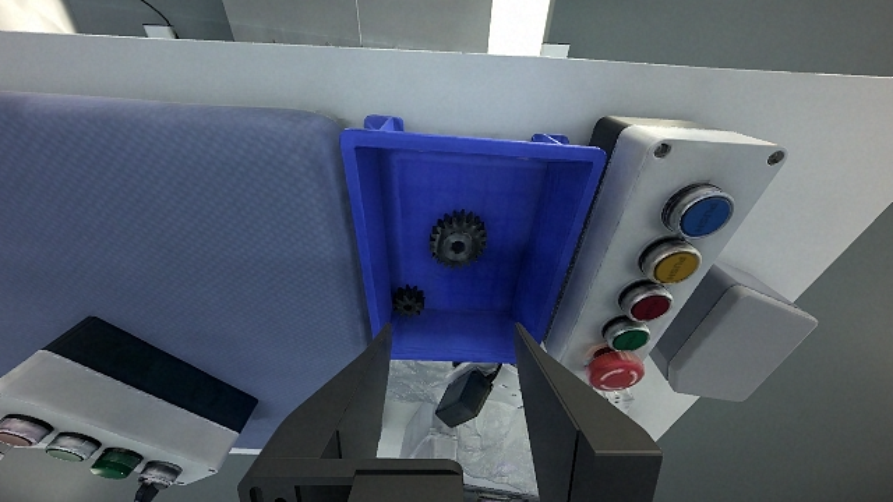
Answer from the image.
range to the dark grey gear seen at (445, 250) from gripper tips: 0.088 m.
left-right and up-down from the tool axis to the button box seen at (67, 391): 0.296 m left / 0.075 m down.
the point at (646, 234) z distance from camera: 0.167 m.
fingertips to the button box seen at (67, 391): 0.308 m.
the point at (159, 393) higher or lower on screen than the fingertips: Lower.
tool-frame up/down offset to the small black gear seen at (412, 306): 0.033 m down.
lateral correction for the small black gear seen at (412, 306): 0.036 m left.
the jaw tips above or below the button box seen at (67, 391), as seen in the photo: Above.
